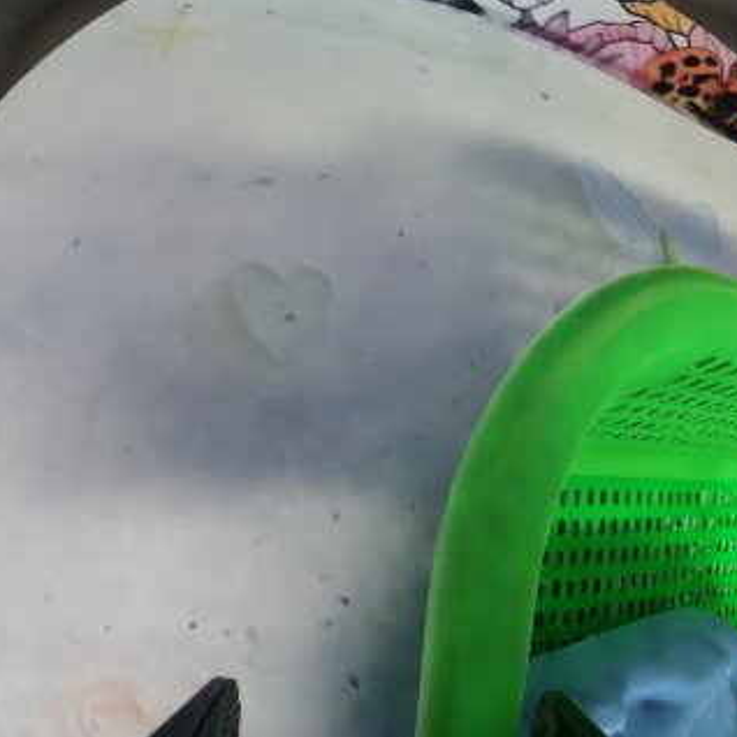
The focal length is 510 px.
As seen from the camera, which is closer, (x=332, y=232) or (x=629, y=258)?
(x=332, y=232)

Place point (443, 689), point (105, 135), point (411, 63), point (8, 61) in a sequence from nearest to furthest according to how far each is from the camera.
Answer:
point (8, 61) → point (443, 689) → point (105, 135) → point (411, 63)

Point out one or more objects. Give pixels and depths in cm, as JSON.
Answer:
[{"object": "green plastic basket", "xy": [724, 369], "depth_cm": 10.9}]

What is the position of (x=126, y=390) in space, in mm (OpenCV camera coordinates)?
(-78, 6, 151)

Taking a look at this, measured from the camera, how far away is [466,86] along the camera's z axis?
0.206m

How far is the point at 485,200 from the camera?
0.195 m

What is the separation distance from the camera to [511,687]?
0.208ft

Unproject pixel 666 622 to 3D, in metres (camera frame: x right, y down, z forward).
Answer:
(0.104, 0.087, 0.140)

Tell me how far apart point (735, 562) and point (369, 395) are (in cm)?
20.4

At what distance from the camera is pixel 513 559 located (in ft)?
0.219

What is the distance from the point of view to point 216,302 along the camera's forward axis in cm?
16.3

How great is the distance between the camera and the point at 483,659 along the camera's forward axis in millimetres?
63

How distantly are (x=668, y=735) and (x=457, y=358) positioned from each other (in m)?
0.150

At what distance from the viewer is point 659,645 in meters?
0.127

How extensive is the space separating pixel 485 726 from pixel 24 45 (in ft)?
0.278

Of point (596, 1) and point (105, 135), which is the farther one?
point (596, 1)

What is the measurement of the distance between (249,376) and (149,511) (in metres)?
0.054

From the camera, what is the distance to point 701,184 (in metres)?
0.240
